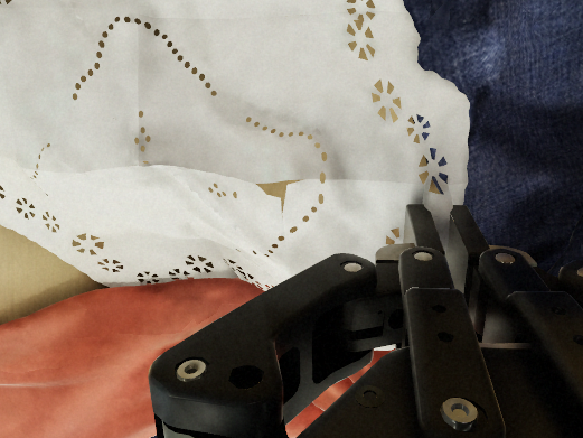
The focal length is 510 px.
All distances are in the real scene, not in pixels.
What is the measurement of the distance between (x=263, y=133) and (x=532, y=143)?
0.483 feet

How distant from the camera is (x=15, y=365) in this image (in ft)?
0.941

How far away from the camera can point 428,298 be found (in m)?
0.100

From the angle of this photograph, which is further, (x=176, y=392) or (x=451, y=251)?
(x=451, y=251)

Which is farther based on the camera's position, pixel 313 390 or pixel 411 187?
pixel 411 187

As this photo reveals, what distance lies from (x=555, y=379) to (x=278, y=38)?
14.0 centimetres

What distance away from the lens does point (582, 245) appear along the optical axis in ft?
0.757

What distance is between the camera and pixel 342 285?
0.376 ft

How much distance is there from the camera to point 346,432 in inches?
3.11

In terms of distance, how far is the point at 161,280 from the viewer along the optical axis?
0.278 metres

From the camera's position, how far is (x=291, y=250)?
7.14 inches

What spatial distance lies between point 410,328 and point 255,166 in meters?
0.094

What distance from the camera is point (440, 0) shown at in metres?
0.192

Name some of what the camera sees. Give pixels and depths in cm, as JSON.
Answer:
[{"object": "white scalloped paper placemat", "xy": [252, 45], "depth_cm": 18.1}]

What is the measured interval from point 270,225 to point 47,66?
9.9 cm

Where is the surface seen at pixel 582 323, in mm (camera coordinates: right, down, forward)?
(54, 19, 91)

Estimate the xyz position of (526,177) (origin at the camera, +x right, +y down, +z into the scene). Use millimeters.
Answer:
(120, -21, 247)
